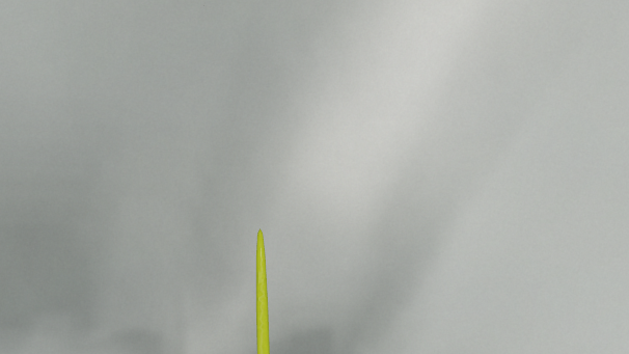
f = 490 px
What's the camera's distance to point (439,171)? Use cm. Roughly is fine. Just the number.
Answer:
10
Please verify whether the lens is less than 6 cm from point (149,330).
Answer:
no
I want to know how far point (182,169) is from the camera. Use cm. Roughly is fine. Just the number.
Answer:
10
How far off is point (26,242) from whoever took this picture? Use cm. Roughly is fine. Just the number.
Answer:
10
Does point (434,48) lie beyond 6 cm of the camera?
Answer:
yes
